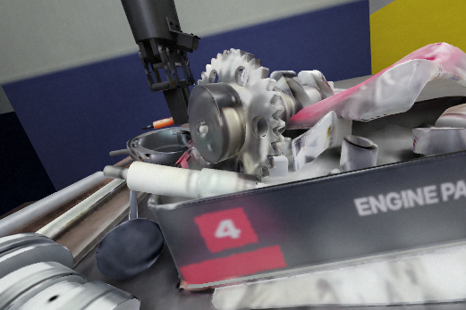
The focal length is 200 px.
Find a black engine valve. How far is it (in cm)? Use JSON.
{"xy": [139, 238], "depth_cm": 9.0}
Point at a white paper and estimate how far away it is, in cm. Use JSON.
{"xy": [436, 281], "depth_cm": 6.5}
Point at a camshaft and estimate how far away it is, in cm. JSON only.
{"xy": [218, 122], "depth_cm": 7.9}
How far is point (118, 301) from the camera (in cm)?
6.1
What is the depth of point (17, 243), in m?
0.08
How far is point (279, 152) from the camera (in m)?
0.08
